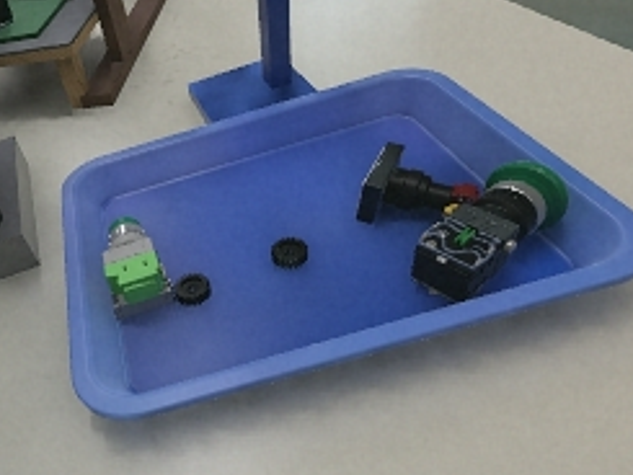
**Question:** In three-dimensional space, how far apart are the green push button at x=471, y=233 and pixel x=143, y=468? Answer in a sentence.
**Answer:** In the real scene, the green push button at x=471, y=233 and pixel x=143, y=468 are separated by 19.6 centimetres, point to point.

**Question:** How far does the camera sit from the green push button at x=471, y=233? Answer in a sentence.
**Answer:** The z-distance from the camera to the green push button at x=471, y=233 is 26.9 centimetres.

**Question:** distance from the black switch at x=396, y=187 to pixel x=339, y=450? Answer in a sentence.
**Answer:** The segment joining the black switch at x=396, y=187 and pixel x=339, y=450 has a length of 16.4 centimetres.

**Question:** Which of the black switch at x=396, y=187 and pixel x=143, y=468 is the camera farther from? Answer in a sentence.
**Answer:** Looking at the black switch at x=396, y=187 and pixel x=143, y=468, the one further back is the black switch at x=396, y=187.

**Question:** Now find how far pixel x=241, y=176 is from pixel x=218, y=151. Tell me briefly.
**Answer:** The estimated distance from pixel x=241, y=176 to pixel x=218, y=151 is 2.9 centimetres.

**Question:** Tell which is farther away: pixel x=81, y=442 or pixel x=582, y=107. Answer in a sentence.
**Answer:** Of the two, pixel x=81, y=442 and pixel x=582, y=107, the farther is pixel x=582, y=107.

